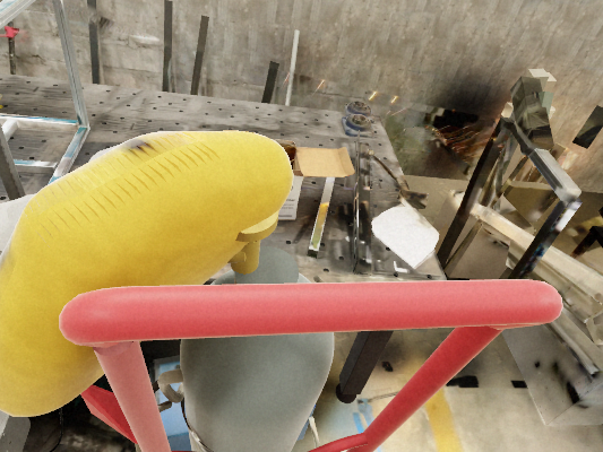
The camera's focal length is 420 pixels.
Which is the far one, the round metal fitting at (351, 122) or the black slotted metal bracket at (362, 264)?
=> The round metal fitting
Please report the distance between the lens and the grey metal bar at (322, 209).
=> 131 cm
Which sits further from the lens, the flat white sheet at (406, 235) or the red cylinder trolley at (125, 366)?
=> The flat white sheet
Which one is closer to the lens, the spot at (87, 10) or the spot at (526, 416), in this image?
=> The spot at (526, 416)
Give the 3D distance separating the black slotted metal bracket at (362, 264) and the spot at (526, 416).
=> 123 cm
